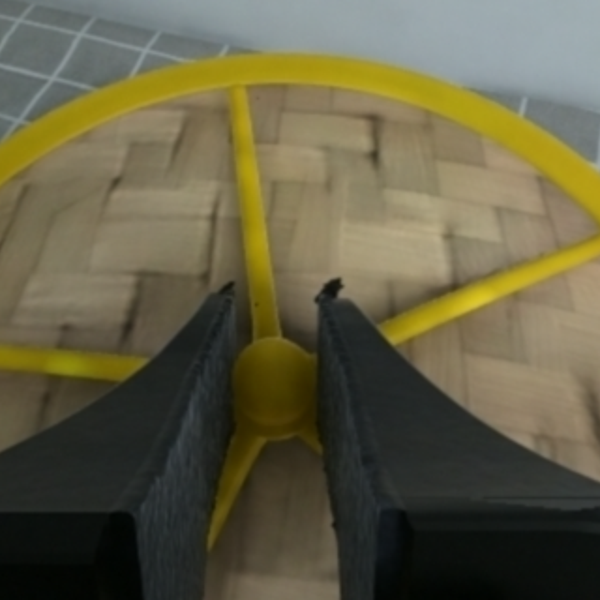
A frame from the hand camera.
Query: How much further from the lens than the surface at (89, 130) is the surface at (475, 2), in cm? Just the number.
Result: 15.3
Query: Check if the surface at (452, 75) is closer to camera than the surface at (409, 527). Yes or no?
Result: No
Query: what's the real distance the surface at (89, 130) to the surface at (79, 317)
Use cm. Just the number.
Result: 6.2
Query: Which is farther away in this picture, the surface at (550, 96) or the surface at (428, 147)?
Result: surface at (550, 96)
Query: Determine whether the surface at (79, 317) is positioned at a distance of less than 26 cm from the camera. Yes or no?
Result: Yes
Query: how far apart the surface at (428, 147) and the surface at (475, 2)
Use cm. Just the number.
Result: 20.8
